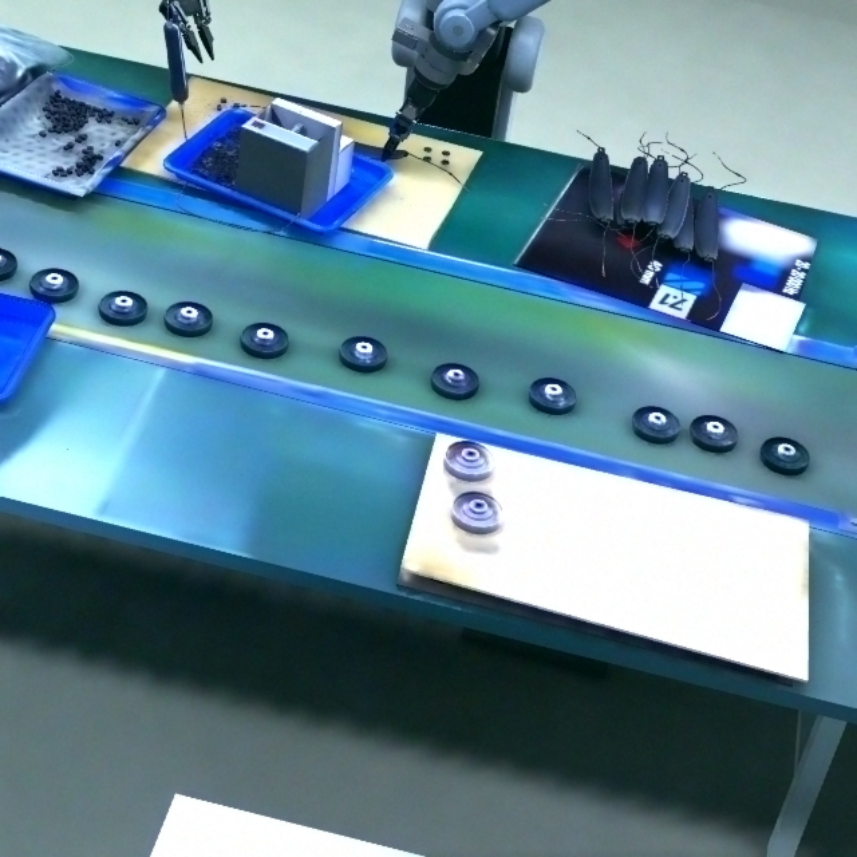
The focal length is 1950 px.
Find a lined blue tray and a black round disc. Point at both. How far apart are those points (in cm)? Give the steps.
Lined blue tray: at (35, 169), depth ≈ 326.7 cm
Black round disc: at (58, 288), depth ≈ 300.3 cm
Offset across the image ≈ 23.6 cm
Depth offset = 326.7 - 300.3 = 26.4 cm
Distance = √(offset across the image² + depth offset²) = √(23.6² + 26.4²) = 35.4 cm
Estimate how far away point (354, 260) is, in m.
3.198
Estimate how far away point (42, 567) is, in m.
3.628
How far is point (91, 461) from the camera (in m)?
2.727
